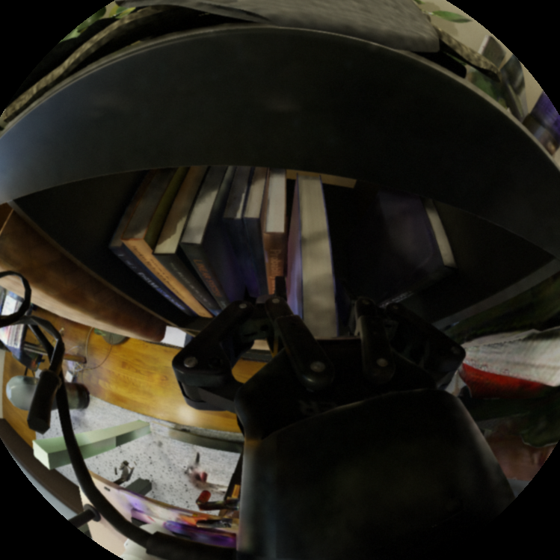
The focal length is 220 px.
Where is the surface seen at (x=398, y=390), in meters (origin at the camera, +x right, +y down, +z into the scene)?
(0.044, 0.042, 0.068)

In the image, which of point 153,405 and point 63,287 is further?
point 153,405

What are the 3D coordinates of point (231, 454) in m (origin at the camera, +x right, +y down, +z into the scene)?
(-0.309, 1.111, 1.093)

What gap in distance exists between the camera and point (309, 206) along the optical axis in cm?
18.5

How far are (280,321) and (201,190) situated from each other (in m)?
0.15

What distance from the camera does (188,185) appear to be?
0.20 metres

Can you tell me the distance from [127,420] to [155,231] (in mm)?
1702

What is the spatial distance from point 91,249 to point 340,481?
8.66 inches

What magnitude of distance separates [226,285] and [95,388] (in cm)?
183.8

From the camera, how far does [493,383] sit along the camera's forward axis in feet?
1.27

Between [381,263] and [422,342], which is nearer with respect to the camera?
[422,342]

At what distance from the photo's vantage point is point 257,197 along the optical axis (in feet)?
0.67

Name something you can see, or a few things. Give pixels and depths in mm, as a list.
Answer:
- brown book (278, 182): 192 mm

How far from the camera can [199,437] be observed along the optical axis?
3.483 feet

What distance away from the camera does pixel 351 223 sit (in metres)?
0.47

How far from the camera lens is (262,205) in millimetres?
200

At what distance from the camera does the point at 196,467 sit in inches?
40.36

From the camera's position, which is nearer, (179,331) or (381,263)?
(381,263)
